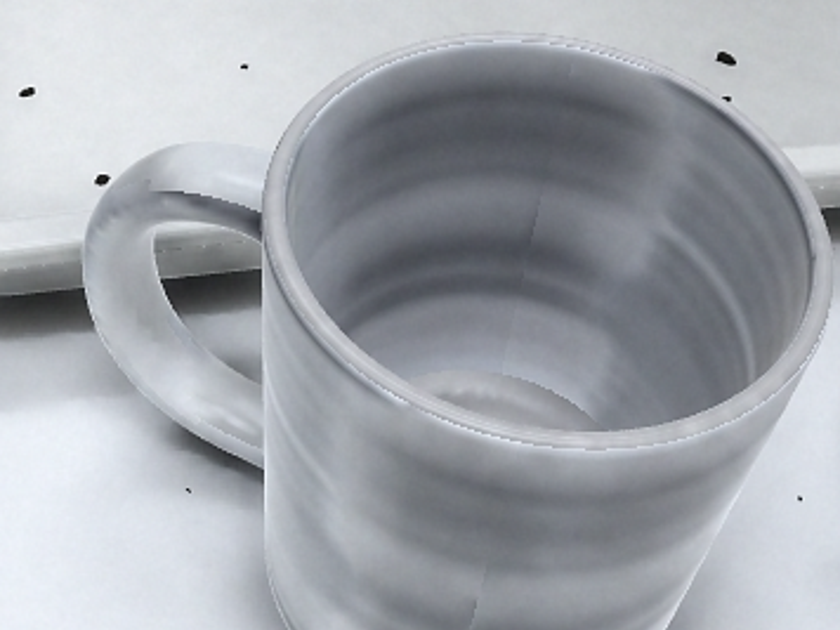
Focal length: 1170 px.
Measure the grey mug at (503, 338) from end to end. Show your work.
Real size: about 9.8 cm
Opposite edges: (336, 77), (677, 609)
Apparent size = sqrt((677 - 336)^2 + (609 - 77)^2) = 632 px
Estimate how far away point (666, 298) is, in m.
0.216
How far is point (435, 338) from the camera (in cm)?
24.5
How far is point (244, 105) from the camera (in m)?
0.308
